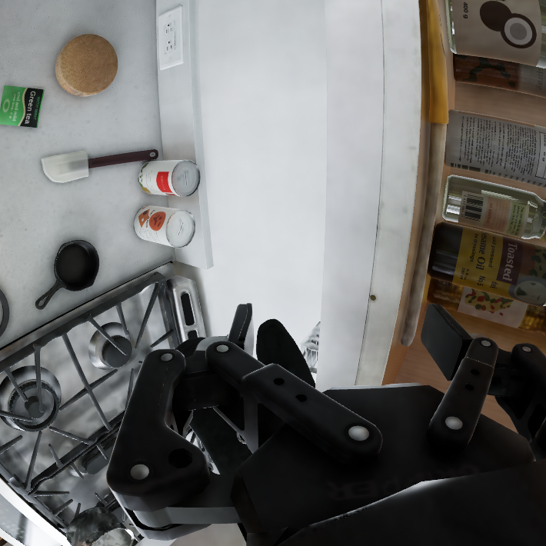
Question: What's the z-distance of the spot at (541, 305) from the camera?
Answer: 24.1 centimetres

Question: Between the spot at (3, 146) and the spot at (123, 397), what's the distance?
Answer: 62.8 centimetres

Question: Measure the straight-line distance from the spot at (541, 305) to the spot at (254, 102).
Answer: 50.8 centimetres

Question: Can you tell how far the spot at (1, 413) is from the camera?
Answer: 38.9 centimetres

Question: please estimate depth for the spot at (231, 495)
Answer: 6.3 centimetres

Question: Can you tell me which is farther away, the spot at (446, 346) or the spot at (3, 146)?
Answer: the spot at (3, 146)

